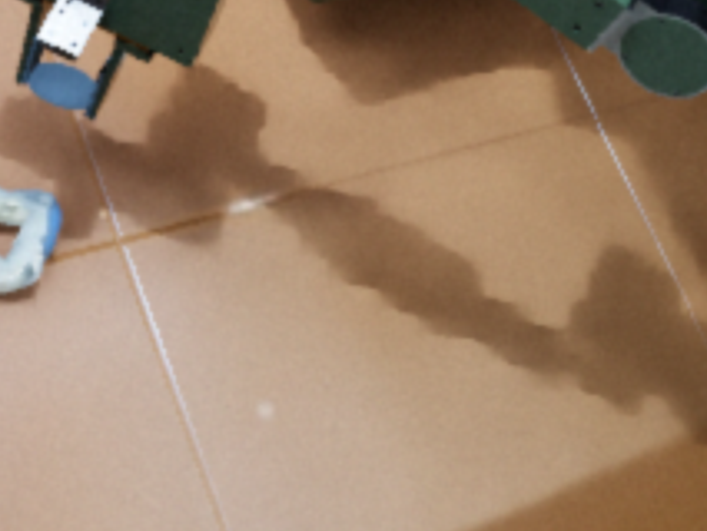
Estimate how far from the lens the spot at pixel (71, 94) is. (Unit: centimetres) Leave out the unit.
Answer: 105.9
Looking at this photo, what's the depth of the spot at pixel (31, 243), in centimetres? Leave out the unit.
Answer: 107.7
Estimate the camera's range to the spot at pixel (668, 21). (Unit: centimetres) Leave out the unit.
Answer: 88.8
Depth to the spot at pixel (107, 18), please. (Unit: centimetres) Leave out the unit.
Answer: 98.3
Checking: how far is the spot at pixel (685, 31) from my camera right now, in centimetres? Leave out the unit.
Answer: 88.8
